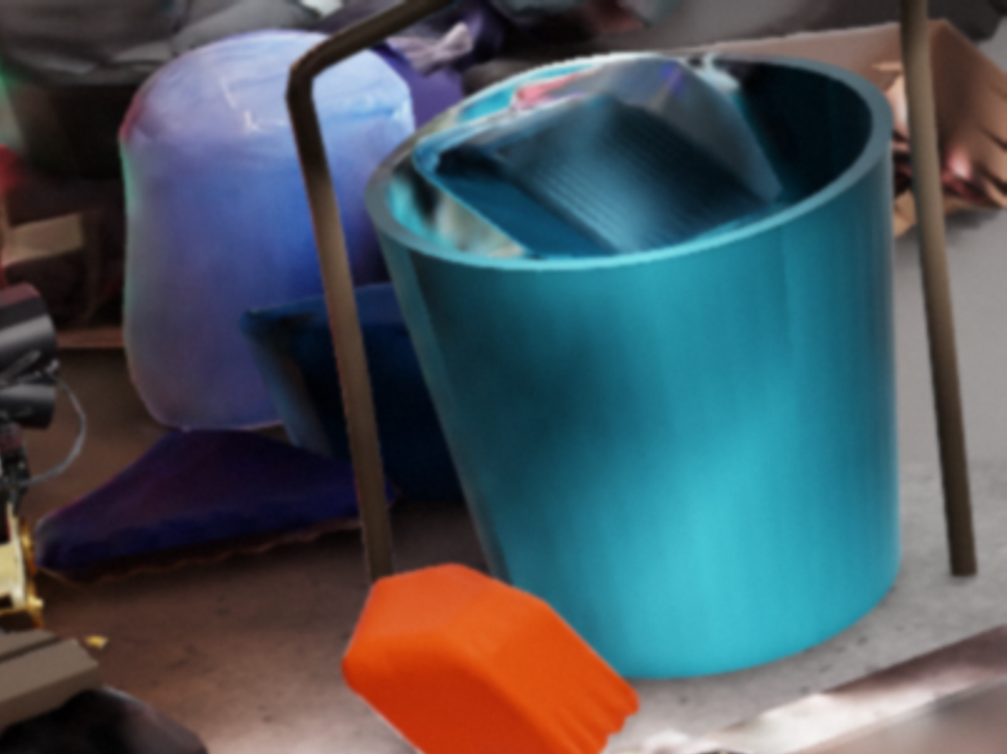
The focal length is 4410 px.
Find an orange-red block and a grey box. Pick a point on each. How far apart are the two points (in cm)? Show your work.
Orange-red block: pixel (431, 637), depth ≈ 348.7 cm
Grey box: pixel (38, 672), depth ≈ 346.0 cm
Offset across the image ≈ 31.0 cm
Depth offset = 348.7 − 346.0 = 2.7 cm
Distance = √(offset across the image² + depth offset²) = √(31.0² + 2.7²) = 31.1 cm
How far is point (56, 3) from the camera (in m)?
4.221
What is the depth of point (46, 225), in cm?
443.8
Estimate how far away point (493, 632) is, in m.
3.504
